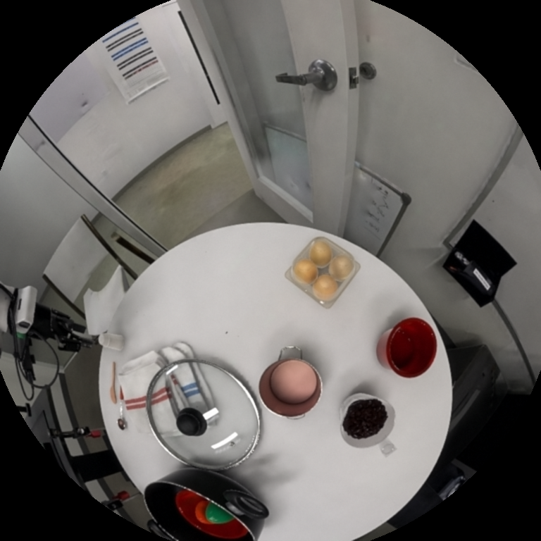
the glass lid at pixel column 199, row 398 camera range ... 0.290 metres
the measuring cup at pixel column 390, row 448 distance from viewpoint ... 0.167 metres
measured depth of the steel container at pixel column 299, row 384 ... 0.307 metres
